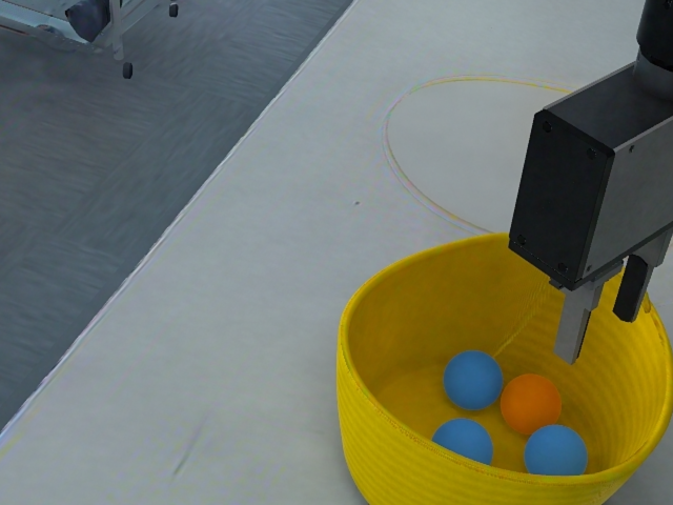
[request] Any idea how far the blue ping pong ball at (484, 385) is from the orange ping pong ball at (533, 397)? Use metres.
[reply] 0.033 metres
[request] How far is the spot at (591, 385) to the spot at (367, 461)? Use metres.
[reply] 0.180 metres
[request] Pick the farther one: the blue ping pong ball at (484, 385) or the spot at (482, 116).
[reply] the spot at (482, 116)
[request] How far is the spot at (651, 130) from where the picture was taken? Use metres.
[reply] 0.570 metres
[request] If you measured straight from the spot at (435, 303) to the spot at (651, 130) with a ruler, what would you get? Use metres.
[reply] 0.284 metres
